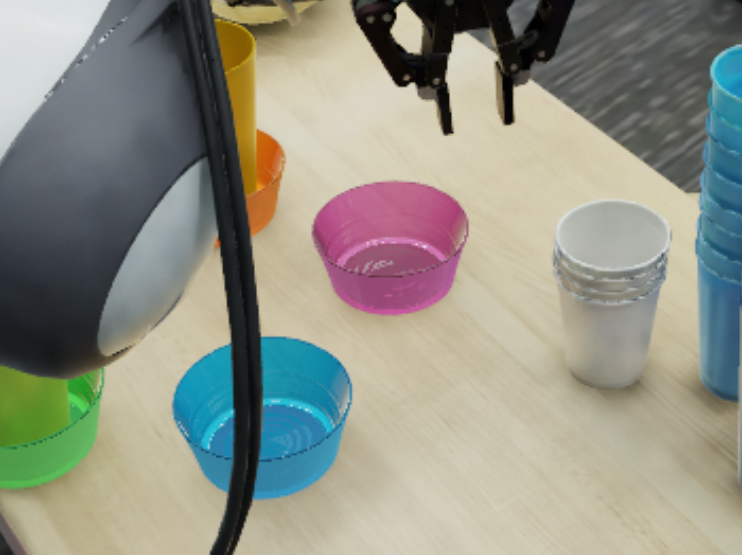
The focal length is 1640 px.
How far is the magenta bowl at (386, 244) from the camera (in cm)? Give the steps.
Real span ≈ 11.2 cm
Edge pixels: (315, 247), (463, 247)
Span in pixels = 463 - 315 = 148 px
Depth = focal length × real span / span in pixels = 1640 × 11.2 / 148 = 124.1 cm
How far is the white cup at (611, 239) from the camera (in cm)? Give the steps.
Real span ≈ 7.9 cm
Edge pixels: (555, 239), (671, 239)
Span in pixels = 671 - 555 = 116 px
Depth = focal length × real span / span in pixels = 1640 × 7.9 / 116 = 111.7 cm
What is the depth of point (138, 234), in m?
0.445
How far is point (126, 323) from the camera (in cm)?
46.0
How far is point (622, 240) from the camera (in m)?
1.156
